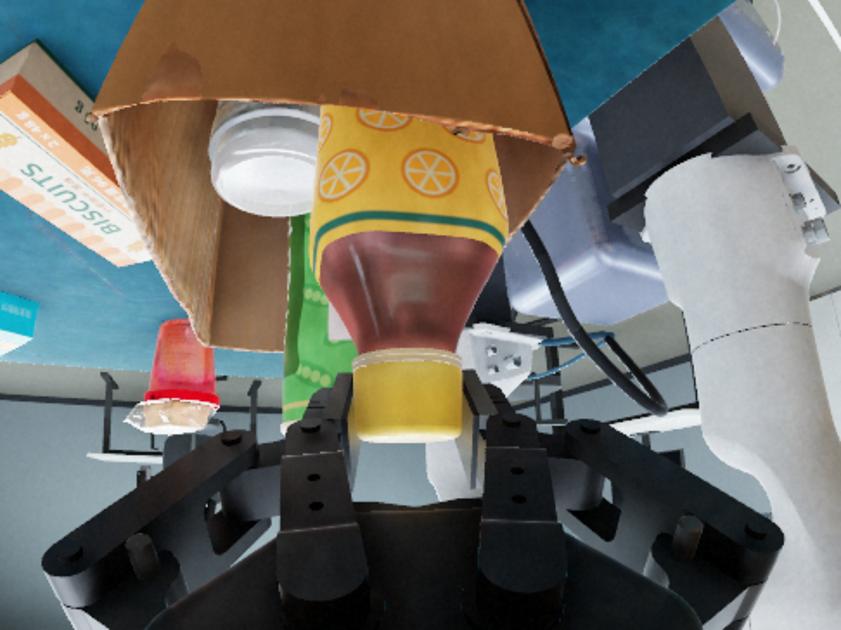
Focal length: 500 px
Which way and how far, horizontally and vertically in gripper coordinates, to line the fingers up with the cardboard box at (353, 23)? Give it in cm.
left by 1.6, up by 11.7

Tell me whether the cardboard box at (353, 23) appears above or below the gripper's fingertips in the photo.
above

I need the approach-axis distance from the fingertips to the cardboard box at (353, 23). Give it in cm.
0.6

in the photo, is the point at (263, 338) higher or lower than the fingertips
higher

